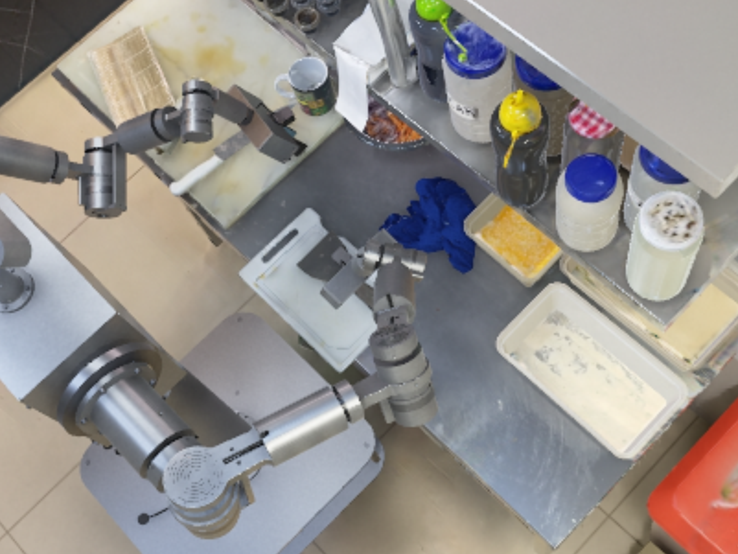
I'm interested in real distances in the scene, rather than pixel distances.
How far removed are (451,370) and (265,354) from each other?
747mm

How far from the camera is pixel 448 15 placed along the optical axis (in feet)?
4.561

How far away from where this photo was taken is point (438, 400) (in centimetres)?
174.0

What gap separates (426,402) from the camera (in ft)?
4.294

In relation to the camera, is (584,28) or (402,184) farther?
(402,184)

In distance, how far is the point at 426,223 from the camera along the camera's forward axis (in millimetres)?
1840

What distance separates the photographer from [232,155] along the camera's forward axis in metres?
1.995

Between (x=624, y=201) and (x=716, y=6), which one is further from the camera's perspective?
(x=624, y=201)

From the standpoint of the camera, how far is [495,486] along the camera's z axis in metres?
1.662

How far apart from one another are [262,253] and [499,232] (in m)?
0.478

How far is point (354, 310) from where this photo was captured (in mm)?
1828

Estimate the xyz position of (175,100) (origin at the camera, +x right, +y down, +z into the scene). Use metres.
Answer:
(-0.419, -0.383, 2.072)

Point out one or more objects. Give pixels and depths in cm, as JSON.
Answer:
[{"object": "white printed mug", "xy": [315, 80], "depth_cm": 201.2}, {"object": "dark sauce bottle", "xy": [527, 173], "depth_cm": 137.9}, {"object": "small white cutting board", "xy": [346, 345], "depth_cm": 180.2}]

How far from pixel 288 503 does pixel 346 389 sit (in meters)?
1.035

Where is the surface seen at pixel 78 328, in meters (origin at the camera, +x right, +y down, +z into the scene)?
(-0.399, 0.071, 1.306)

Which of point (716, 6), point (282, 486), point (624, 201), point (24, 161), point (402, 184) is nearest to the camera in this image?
point (716, 6)

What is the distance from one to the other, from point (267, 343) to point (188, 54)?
0.729 metres

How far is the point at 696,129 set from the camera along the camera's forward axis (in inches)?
39.23
